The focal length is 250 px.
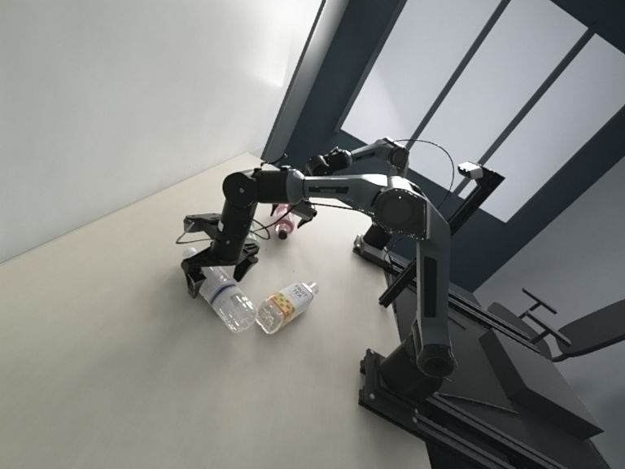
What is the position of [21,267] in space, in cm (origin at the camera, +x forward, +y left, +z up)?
(41.3, 48.3, -5.5)

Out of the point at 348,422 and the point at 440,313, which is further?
the point at 348,422

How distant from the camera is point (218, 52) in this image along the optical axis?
70.2 cm

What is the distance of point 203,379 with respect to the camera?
407 mm

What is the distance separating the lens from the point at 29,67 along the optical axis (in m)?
0.321

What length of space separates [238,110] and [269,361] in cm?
96.9

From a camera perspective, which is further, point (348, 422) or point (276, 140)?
point (276, 140)

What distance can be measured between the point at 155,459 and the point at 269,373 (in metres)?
0.195

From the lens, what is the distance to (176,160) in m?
0.763

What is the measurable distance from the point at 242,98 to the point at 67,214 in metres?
0.759

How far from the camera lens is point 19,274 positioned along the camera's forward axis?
15.90 inches

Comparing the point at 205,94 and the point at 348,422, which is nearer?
the point at 348,422

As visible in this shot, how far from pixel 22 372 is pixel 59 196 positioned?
0.952 feet

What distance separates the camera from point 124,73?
45.5 centimetres

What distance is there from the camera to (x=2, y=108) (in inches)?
12.39

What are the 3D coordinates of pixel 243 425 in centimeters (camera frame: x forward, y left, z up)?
(38.2, 10.5, -29.3)

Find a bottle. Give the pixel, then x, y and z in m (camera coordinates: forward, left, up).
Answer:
(283,304), at (0.534, 0.062, -0.149)

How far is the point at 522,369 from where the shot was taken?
2.502 feet
